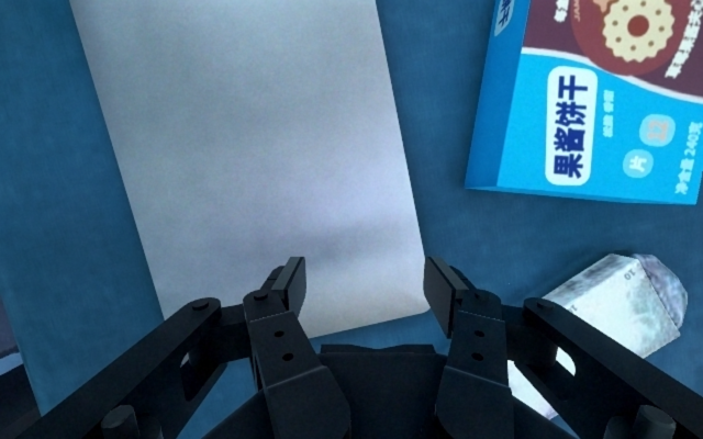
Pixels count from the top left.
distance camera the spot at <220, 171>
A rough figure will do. 20 centimeters
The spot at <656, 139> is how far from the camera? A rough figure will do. 18 centimeters
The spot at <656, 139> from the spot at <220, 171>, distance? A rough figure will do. 30 centimeters
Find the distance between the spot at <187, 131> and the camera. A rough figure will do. 20 centimeters
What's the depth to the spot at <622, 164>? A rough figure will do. 18 centimeters
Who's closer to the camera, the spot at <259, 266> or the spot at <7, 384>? The spot at <259, 266>
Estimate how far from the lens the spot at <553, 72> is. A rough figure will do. 17 centimeters
